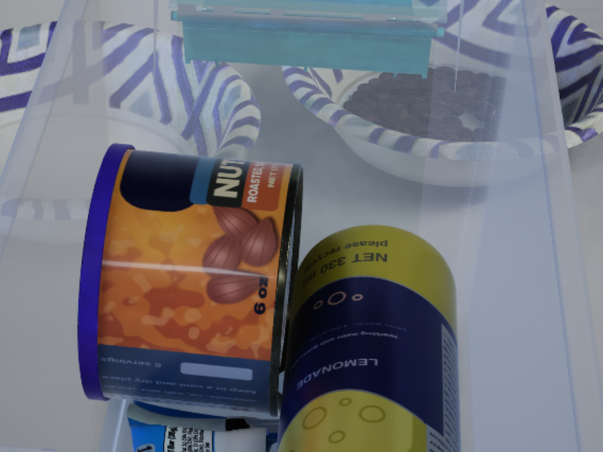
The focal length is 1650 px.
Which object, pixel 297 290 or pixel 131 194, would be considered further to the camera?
pixel 297 290

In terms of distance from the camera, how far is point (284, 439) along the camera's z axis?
1.615 ft

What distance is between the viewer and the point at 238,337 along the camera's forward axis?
51.2cm

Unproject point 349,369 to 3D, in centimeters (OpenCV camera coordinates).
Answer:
(1.4, 4.3, 49.6)

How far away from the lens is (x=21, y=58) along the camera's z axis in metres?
0.71

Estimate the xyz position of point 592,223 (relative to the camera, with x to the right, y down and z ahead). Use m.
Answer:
(0.119, -0.001, 0.672)

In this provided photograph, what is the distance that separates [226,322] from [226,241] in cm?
2.5

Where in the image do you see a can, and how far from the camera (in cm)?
[228,347], 51.4 cm

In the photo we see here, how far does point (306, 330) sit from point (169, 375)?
4.6 centimetres

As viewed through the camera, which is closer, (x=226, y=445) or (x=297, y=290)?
(x=226, y=445)

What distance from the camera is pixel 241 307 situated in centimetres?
51.0

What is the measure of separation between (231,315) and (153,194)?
0.05m

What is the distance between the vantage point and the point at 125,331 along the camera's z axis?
0.51 metres

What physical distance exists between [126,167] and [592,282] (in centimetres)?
20.6

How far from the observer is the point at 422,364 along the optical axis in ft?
1.66

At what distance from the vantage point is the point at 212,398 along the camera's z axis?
0.53 meters

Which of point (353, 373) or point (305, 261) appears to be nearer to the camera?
point (353, 373)

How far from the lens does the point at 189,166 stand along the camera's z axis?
0.53m
